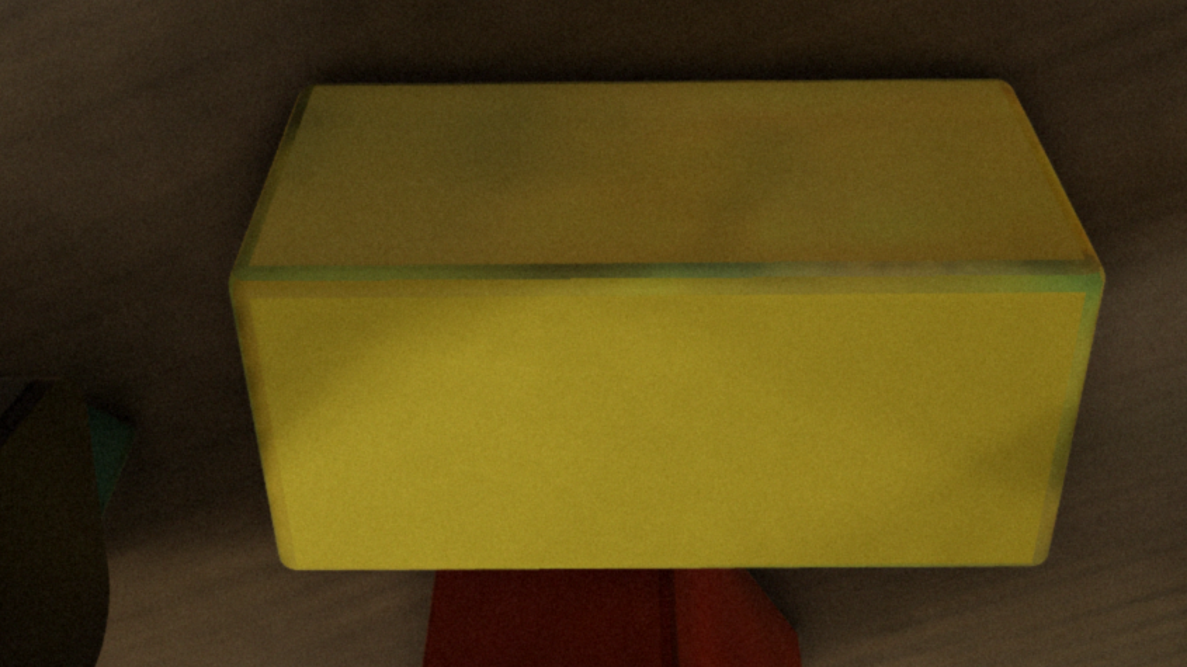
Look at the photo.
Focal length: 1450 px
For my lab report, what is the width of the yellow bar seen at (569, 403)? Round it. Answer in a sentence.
I'd put it at 0.04 m.
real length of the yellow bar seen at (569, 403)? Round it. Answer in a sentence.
It's 0.06 m long.
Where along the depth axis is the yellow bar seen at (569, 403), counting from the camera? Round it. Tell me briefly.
Estimated at 0.11 m.
